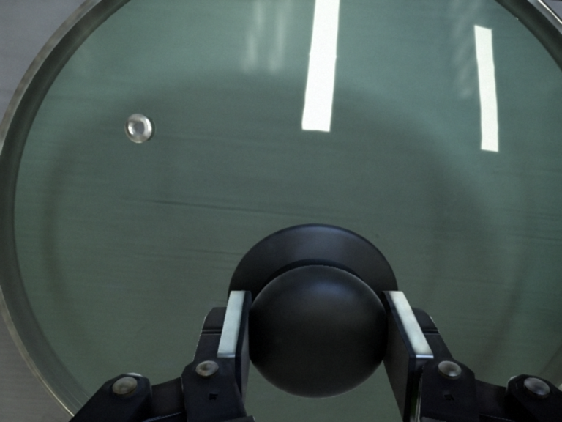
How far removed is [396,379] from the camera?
0.451 feet

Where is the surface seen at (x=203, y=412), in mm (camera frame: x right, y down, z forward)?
(-17, 43, 104)

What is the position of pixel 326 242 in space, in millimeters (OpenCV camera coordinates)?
(15, 10, 157)

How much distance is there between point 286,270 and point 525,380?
0.074 metres

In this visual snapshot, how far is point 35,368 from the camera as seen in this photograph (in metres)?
0.201

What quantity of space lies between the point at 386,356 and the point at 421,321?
0.016m

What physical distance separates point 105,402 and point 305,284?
6.1 centimetres

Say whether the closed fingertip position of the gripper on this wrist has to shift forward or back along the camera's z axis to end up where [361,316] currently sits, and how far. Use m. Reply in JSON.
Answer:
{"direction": "back", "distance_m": 0.024}

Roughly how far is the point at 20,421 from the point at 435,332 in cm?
25.5

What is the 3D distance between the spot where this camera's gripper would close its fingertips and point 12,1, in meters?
0.181

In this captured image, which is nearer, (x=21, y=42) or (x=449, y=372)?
(x=449, y=372)

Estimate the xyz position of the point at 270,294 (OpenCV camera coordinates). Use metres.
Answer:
(-0.003, 0.025, 0.143)

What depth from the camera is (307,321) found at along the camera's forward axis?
0.454ft

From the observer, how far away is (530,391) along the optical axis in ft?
0.356

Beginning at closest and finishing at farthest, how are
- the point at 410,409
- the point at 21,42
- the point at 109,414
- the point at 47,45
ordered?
the point at 109,414 → the point at 410,409 → the point at 47,45 → the point at 21,42

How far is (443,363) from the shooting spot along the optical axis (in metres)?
0.117

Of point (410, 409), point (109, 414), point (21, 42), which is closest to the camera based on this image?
point (109, 414)

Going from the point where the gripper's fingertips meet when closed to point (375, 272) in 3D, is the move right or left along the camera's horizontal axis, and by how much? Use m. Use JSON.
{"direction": "right", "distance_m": 0.021}

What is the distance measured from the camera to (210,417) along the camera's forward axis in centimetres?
10.2

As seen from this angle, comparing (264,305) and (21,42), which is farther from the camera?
(21,42)

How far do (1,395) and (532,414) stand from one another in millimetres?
279

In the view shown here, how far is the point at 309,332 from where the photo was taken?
0.139m

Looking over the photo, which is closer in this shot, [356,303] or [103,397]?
[103,397]

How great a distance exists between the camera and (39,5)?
20.5cm

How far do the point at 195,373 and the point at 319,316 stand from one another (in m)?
0.040

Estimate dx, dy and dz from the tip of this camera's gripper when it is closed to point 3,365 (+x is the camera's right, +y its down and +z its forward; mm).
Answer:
(-165, 51, 101)

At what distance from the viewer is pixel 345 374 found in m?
0.145
